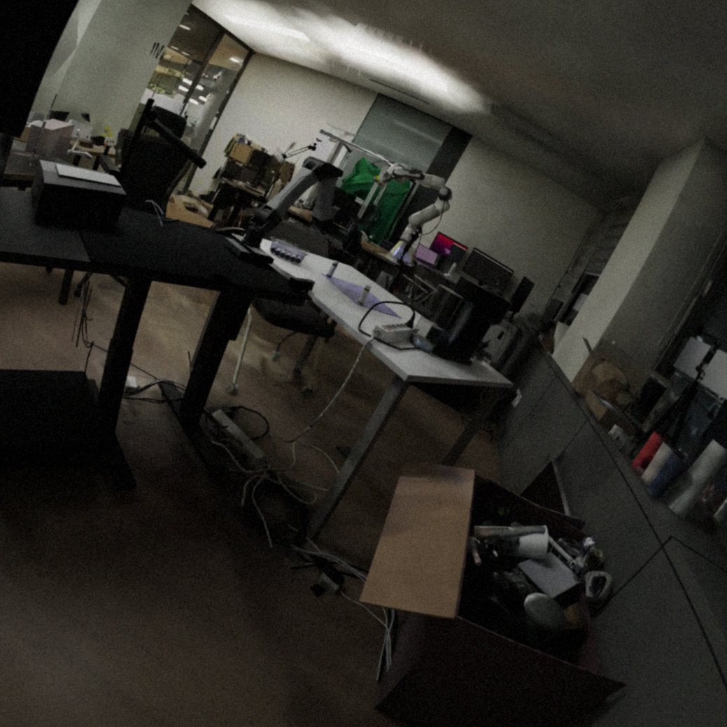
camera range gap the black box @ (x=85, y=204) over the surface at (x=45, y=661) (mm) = 310
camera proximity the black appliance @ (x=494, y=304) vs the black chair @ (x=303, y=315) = black appliance
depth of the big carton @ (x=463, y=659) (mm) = 812
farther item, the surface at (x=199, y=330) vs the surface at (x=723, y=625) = surface at (x=199, y=330)
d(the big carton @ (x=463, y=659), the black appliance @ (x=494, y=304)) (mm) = 1221
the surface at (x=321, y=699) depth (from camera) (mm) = 943
